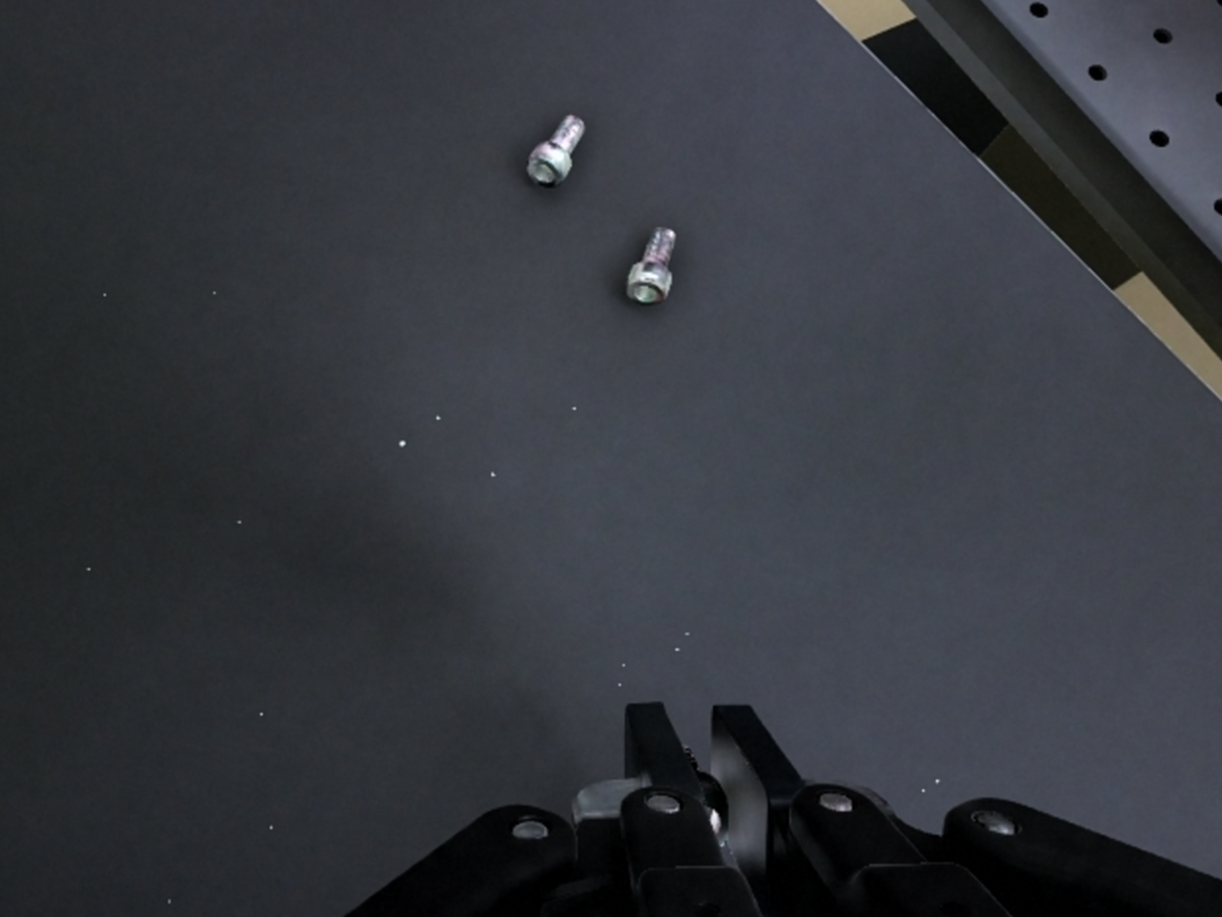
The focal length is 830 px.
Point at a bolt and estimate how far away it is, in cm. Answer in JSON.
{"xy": [559, 149], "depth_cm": 26.0}
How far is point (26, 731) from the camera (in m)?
0.225
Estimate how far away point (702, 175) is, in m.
0.273
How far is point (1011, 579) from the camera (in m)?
0.238
